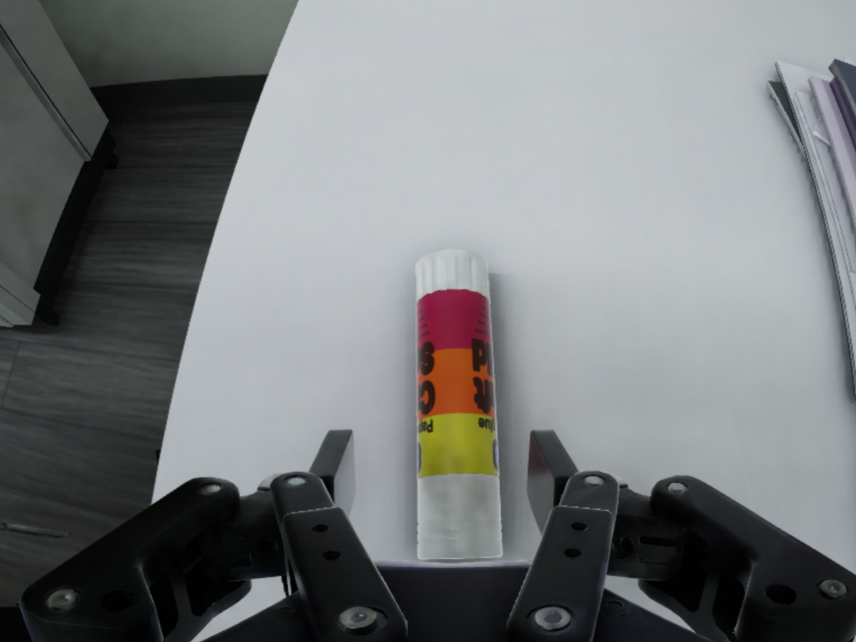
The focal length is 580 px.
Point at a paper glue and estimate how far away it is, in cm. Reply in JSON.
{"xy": [463, 426], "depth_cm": 19.3}
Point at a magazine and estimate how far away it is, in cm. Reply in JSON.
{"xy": [791, 80], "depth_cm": 29.3}
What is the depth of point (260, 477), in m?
0.215
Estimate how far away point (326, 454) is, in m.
0.146
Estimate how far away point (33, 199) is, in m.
1.049
